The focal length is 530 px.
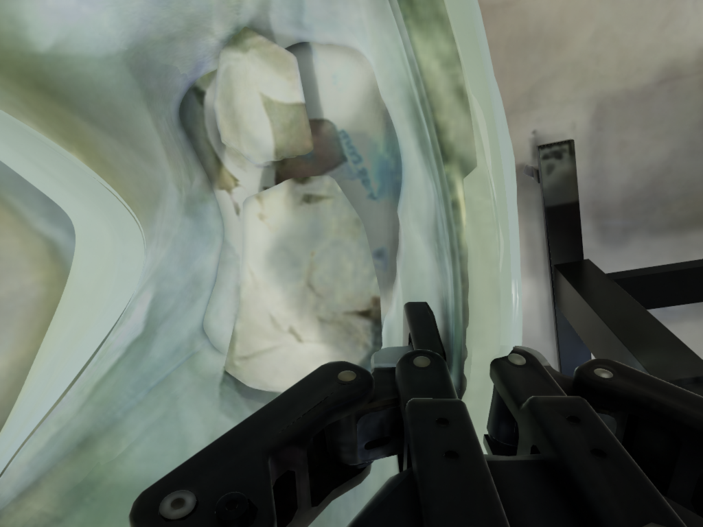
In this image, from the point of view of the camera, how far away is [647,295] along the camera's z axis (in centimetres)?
104.5

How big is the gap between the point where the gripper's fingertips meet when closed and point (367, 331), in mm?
73

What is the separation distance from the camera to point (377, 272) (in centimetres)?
31.2

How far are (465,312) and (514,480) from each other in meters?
0.043

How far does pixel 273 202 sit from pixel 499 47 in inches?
41.51

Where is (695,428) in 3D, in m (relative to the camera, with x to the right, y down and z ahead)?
(0.067, 0.032, 0.103)

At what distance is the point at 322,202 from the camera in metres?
0.232

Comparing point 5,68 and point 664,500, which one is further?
point 5,68

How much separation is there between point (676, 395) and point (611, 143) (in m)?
1.215

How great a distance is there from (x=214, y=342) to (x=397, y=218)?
138mm

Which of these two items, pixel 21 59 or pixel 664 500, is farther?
pixel 21 59

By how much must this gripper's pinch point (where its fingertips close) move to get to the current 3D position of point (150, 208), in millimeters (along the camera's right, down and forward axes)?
(-102, -41, 19)

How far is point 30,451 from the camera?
197mm

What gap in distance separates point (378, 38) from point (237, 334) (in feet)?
0.566

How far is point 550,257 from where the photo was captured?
114.3 centimetres

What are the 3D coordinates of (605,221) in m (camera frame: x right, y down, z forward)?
(0.593, -0.099, 1.228)

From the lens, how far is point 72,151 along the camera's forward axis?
0.163 m

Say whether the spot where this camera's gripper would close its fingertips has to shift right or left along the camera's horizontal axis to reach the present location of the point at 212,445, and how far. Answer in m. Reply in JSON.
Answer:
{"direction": "left", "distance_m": 0.054}

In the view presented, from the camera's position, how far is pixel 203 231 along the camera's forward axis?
0.922 ft

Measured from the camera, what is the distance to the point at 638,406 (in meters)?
0.111

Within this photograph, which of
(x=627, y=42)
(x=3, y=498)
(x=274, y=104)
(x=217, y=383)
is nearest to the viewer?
(x=3, y=498)

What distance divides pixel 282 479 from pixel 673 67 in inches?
51.62

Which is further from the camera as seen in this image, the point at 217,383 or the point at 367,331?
the point at 217,383

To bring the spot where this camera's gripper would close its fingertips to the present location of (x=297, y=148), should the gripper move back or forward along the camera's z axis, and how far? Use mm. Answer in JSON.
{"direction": "forward", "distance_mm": 72}

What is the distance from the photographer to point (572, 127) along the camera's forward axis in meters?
1.171

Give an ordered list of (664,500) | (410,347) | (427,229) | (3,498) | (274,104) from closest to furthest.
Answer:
(664,500)
(410,347)
(427,229)
(3,498)
(274,104)

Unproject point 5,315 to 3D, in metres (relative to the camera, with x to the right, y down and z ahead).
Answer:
(-0.122, 0.018, 0.184)
